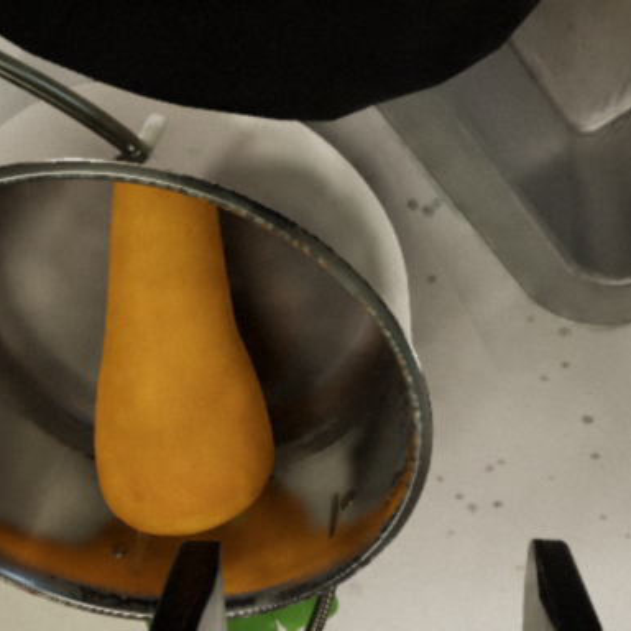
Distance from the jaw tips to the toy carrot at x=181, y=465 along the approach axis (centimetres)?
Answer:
6.0 cm
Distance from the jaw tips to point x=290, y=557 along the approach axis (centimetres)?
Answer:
6.8 cm
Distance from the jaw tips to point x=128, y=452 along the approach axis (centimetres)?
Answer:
6.3 cm
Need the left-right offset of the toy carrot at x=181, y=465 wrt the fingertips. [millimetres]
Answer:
left 46 mm
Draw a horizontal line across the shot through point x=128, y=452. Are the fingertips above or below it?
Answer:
below
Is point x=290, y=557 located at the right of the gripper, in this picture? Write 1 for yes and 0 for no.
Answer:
0
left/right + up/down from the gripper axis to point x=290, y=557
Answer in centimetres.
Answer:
left 2.1 cm, down 3.6 cm
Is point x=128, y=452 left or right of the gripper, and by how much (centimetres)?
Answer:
left 5.8 cm
